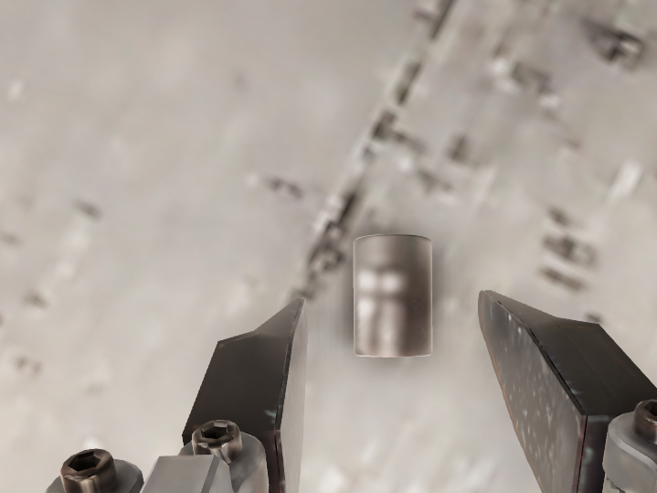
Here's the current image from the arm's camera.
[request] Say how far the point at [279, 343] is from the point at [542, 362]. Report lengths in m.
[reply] 0.040 meters
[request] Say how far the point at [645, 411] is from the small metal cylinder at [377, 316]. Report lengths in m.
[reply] 0.067 meters
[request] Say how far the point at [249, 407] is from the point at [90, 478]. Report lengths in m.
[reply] 0.023 meters
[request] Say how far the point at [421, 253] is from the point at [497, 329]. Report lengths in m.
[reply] 0.024 meters
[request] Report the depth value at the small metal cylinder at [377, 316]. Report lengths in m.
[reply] 0.129 meters
